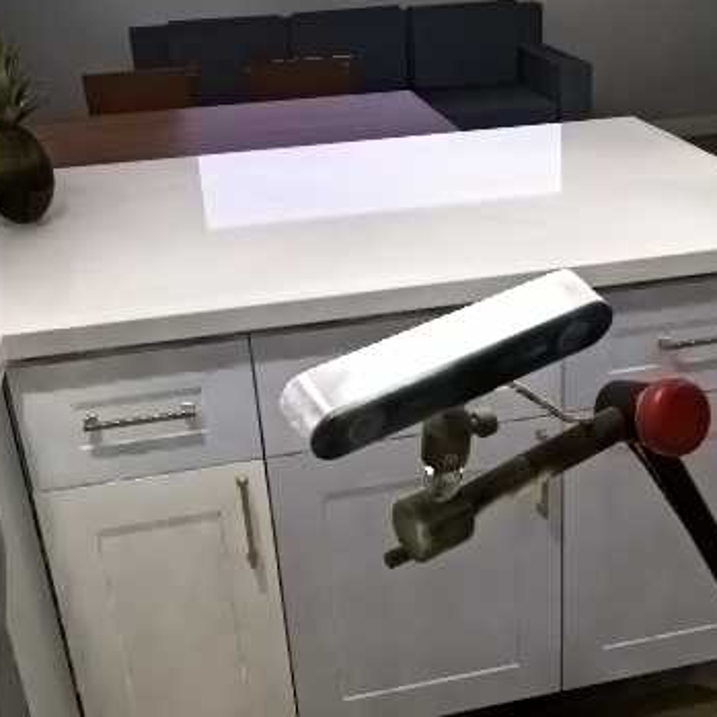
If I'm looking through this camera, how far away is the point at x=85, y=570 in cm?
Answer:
Looks like 166 cm.
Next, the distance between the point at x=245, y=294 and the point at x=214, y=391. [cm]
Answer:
Looks like 15 cm.
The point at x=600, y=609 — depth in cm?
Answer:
That's 186 cm.
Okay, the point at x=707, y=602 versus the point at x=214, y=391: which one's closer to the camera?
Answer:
Looks like the point at x=214, y=391.
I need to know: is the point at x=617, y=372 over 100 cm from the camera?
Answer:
Yes.
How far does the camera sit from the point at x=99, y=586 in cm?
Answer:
It's about 168 cm away.
